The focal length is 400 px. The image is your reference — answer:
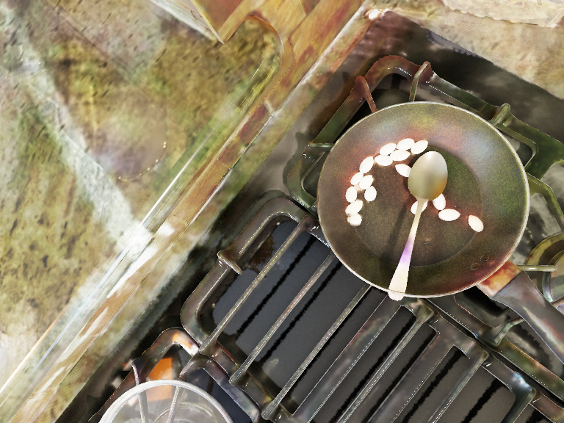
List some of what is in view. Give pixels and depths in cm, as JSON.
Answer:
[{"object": "stove grate", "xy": [421, 366], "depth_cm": 43.1}, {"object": "black frying pan", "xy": [464, 255], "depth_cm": 41.2}, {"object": "spoon", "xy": [424, 178], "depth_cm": 43.7}]

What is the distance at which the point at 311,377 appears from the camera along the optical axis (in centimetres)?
48.2

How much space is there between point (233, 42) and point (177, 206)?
0.218 m

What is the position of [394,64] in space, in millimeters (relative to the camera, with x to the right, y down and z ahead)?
(142, -185, 510)

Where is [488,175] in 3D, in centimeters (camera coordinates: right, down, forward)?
(21.4, -3.7, 41.8)

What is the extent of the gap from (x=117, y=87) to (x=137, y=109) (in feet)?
0.134

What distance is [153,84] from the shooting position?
0.424 metres

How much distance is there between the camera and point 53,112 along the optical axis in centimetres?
45.2

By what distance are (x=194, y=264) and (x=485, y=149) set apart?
380 mm

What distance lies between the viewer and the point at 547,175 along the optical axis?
1.528 ft

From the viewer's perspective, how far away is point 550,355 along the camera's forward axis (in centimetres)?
42.8

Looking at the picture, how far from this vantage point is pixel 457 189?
430 mm

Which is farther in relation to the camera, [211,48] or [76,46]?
[76,46]

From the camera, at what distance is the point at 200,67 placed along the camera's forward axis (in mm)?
413

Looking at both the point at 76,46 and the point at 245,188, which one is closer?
the point at 76,46

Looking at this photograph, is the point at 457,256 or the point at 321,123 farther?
the point at 321,123

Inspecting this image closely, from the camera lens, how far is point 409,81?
0.523m

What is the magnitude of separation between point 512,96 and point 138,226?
460 mm
